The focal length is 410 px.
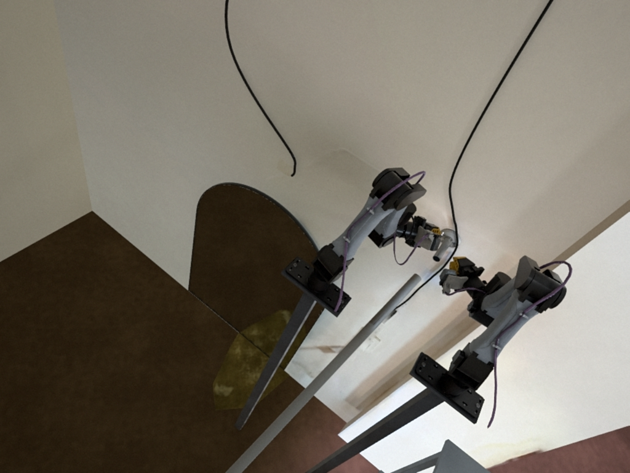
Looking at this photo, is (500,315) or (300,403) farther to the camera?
(300,403)

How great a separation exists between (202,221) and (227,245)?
0.19 meters

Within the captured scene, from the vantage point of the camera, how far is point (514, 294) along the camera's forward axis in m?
0.99

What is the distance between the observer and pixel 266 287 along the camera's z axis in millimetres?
2220

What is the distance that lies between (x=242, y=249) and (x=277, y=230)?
1.121ft

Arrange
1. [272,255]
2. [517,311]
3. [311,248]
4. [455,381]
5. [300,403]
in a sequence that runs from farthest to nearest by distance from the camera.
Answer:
1. [272,255]
2. [311,248]
3. [300,403]
4. [455,381]
5. [517,311]

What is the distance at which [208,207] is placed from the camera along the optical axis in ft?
6.90

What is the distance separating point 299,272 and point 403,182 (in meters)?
0.43

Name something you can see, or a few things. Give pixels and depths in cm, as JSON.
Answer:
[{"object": "grey pole", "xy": [335, 364], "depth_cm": 124.9}, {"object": "black cable", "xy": [530, 34], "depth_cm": 95.3}, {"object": "black cord", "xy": [274, 129], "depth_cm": 155.3}]

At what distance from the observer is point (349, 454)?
1.70 meters

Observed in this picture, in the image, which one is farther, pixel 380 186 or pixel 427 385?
pixel 427 385

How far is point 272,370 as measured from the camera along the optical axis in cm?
167.2

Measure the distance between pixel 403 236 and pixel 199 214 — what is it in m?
1.27

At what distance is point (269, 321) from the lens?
94.81 inches

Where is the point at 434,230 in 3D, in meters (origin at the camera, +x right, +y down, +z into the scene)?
(0.384, -0.019, 1.320)

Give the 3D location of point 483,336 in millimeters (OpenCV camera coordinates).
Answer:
(425, 253, 1039)

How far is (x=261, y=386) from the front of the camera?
183.2 cm

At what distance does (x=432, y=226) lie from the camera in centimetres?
130.4
